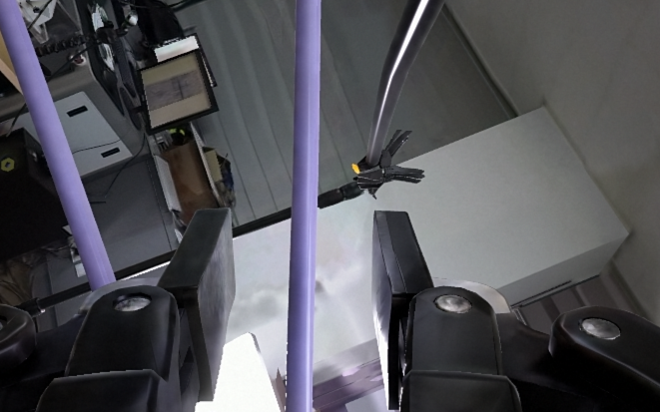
**please estimate depth for the spot at (29, 83)
Answer in inches. Tell me briefly.**
Close to 6.9 in.

**please estimate depth for the purple clothes hanger seen at (306, 114)
Answer in inches. Tell me briefly.**
Close to 6.9 in.

**please estimate depth for the spot at (320, 197)
Answer in inches. Tell me briefly.**
Close to 50.7 in.

**please estimate depth for the spot at (385, 131)
Answer in inches. Tell me briefly.**
Close to 30.3 in.

**please estimate depth for the spot at (643, 339)
Answer in inches. Tell me briefly.**
Close to 3.2 in.

**please estimate depth for the spot at (429, 283)
Answer in inches. Tell me briefly.**
Close to 3.9 in.

**What's the range from the camera to the spot at (32, 54), in inches? Answer in a sentence.**
It's roughly 7.0 in from the lens.

**need distance the purple clothes hanger seen at (306, 114) to the spot at (429, 283)
Answer in inches. Answer in a sentence.**
It comes to 3.4 in.

